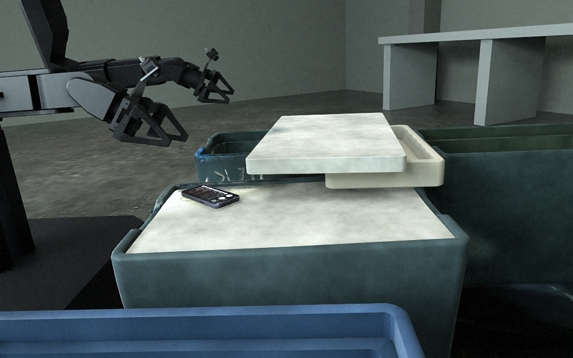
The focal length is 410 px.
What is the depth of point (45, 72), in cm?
70.3
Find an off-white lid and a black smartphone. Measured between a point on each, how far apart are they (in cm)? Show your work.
Off-white lid: at (337, 145), depth ≈ 95.1 cm
Black smartphone: at (209, 193), depth ≈ 96.9 cm
Difference in the image plane ≈ 31.9 cm
Depth difference = 96.9 - 95.1 = 1.8 cm
Distance = sqrt(difference in the image plane^2 + depth difference^2) = sqrt(31.9^2 + 1.8^2) = 32.0 cm
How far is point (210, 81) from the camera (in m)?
1.154
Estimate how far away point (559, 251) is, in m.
1.262
